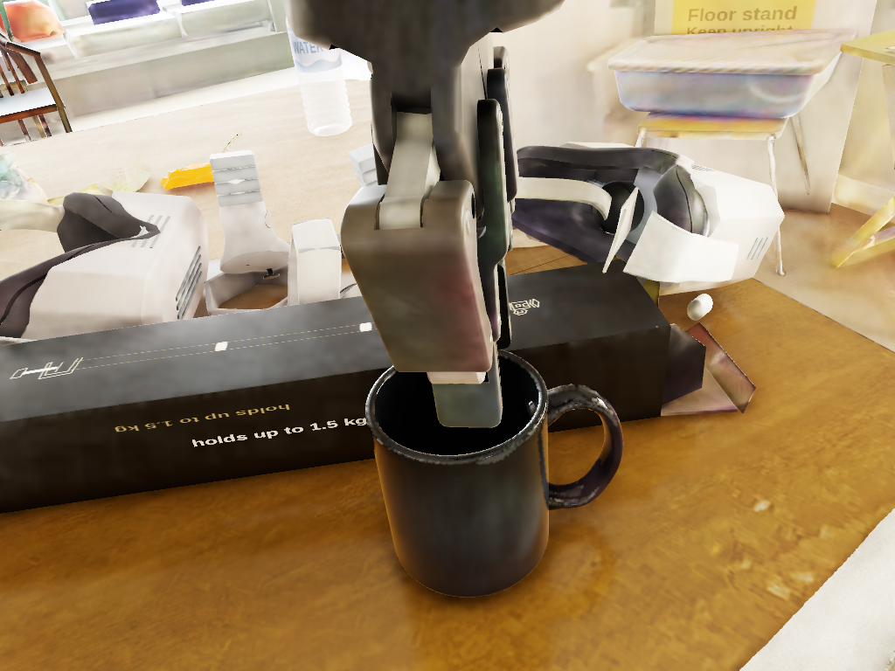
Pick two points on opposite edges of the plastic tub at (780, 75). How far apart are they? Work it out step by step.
Physical size: about 61.5 cm
Opposite edges: (616, 81), (832, 71)
Size in pixels = sqrt((832 - 616)^2 + (81 - 71)^2) = 216 px
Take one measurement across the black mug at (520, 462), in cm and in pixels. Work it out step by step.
Physical size: about 11.9 cm
Opposite edges: (382, 493), (623, 440)
Size in pixels = sqrt((623 - 382)^2 + (493 - 440)^2) = 247 px
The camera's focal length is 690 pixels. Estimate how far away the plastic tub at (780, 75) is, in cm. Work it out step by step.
Depth = focal length * physical size / size in pixels = 690 * 61.5 / 216 = 196.5 cm
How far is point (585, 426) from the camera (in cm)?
42.5
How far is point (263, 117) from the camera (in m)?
1.059
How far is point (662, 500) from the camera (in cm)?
37.4
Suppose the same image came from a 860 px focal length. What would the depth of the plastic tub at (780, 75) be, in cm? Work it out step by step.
Depth = focal length * physical size / size in pixels = 860 * 61.5 / 216 = 244.9 cm
